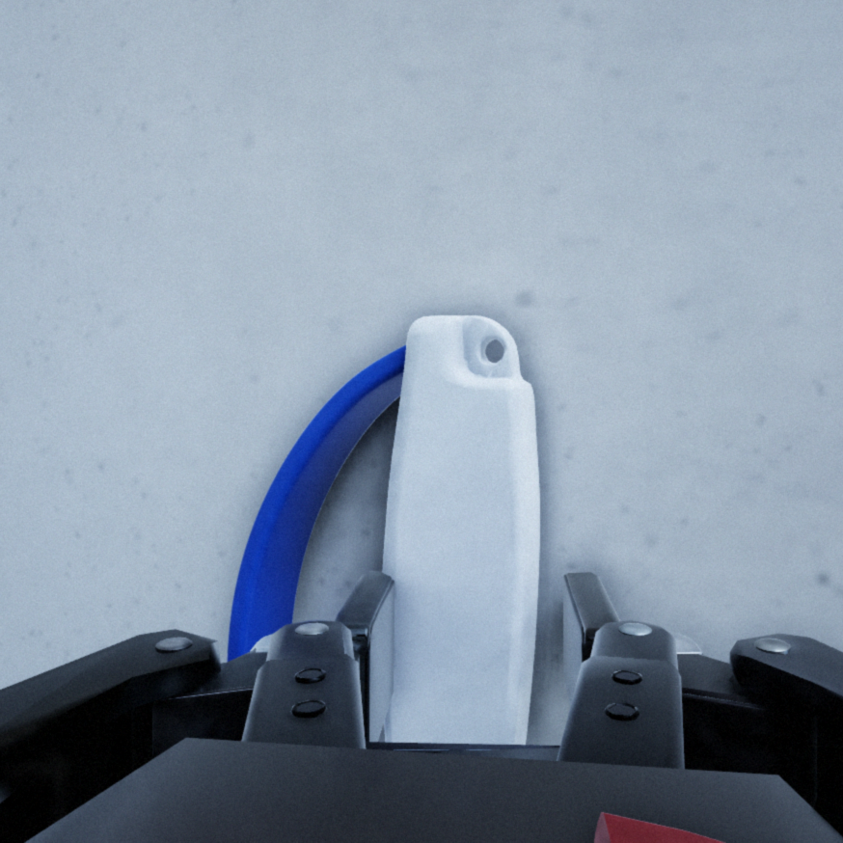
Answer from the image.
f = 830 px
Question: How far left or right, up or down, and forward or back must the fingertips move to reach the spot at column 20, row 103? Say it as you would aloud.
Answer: Twelve centimetres left, twelve centimetres up, five centimetres forward

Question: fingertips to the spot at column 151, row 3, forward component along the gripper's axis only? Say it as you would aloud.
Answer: Four centimetres

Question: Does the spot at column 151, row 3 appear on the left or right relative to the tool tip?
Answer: Left

